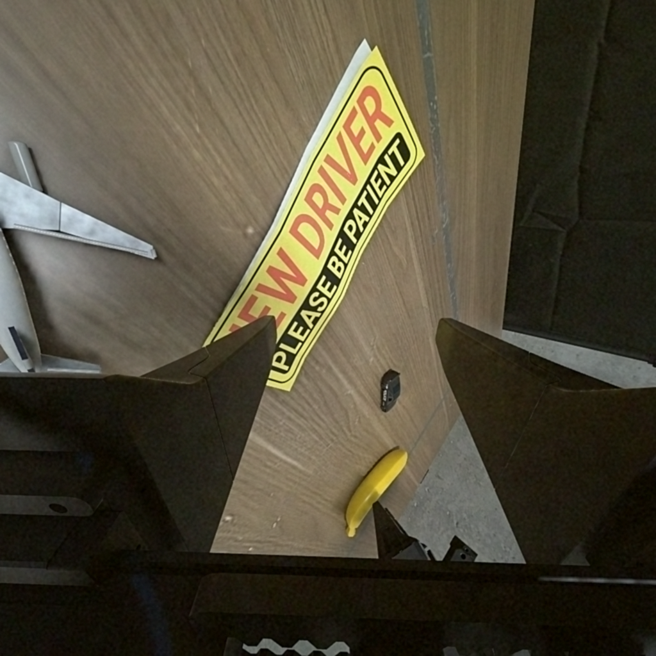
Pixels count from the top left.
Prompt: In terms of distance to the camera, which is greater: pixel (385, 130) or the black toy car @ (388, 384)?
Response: the black toy car @ (388, 384)

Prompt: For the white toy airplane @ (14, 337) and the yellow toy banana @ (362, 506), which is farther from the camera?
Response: the yellow toy banana

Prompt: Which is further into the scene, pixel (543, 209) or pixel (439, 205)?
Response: pixel (543, 209)

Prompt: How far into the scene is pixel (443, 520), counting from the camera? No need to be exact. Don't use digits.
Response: seventy centimetres

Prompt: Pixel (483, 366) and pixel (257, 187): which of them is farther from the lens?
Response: pixel (257, 187)

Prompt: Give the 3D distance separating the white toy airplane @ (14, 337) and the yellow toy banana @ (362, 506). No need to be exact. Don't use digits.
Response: forty-seven centimetres

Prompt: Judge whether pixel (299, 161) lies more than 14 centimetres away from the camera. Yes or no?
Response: yes

